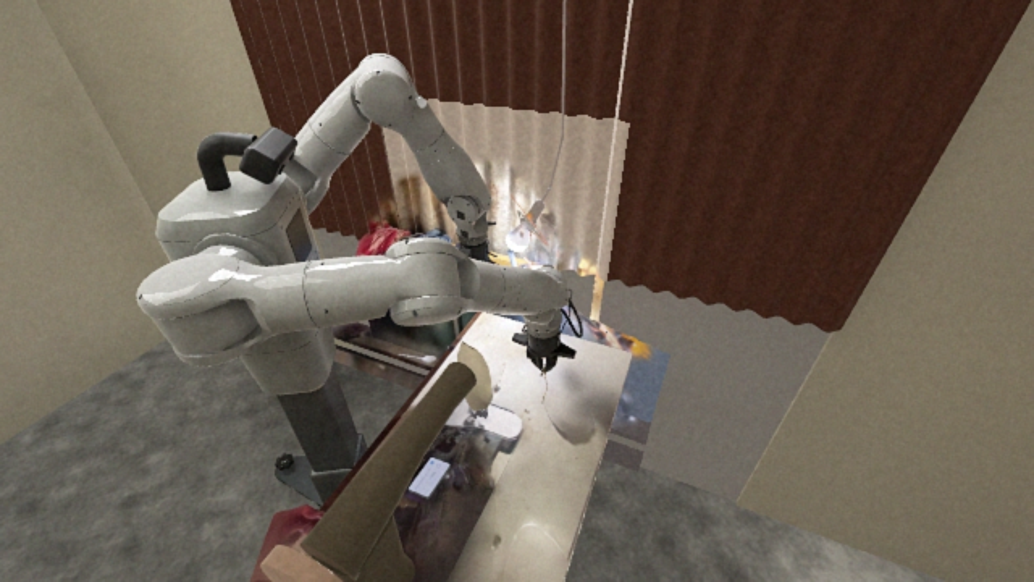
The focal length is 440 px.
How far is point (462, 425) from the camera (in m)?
1.046
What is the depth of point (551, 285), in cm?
80.5
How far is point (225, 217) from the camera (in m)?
0.633
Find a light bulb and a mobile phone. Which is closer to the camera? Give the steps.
Light bulb: pixel (521, 241), depth: about 117.8 cm
Mobile phone: pixel (430, 469), depth: about 94.9 cm
Comparison: 94.9 < 117.8
Answer: mobile phone
